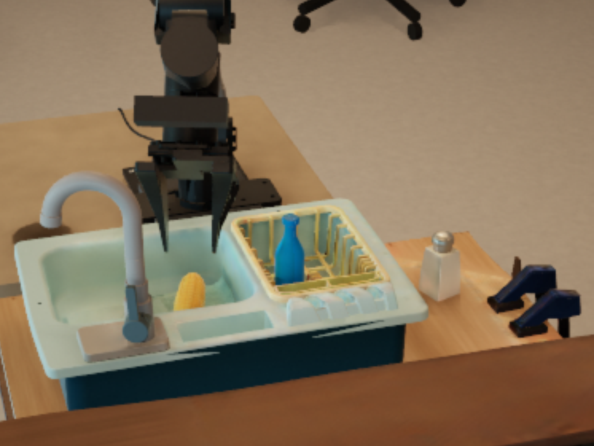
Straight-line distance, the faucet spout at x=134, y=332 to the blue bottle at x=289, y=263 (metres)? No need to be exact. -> 0.2
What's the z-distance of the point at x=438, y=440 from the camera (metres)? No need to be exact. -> 1.2
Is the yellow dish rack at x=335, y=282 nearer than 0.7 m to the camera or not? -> No
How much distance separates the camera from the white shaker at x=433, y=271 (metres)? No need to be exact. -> 1.5
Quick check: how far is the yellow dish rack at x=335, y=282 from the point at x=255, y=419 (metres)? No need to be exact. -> 0.3
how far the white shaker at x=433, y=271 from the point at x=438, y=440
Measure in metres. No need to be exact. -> 0.4
